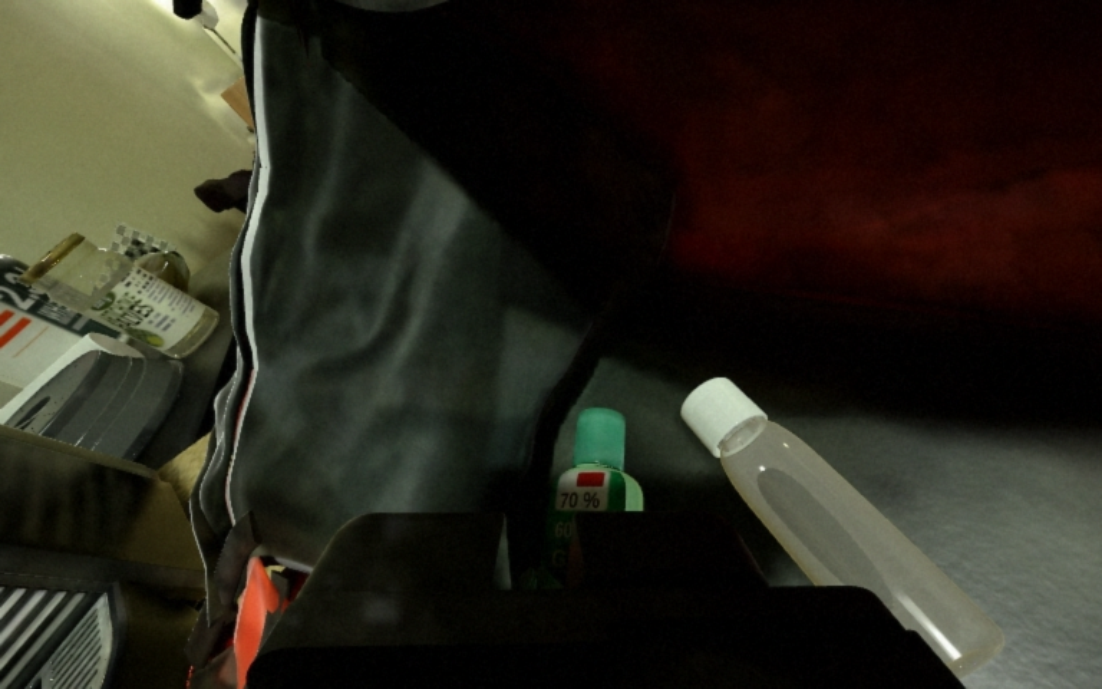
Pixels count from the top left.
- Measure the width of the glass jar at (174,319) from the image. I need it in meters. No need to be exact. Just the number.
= 0.09
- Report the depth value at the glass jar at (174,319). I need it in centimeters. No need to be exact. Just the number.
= 58
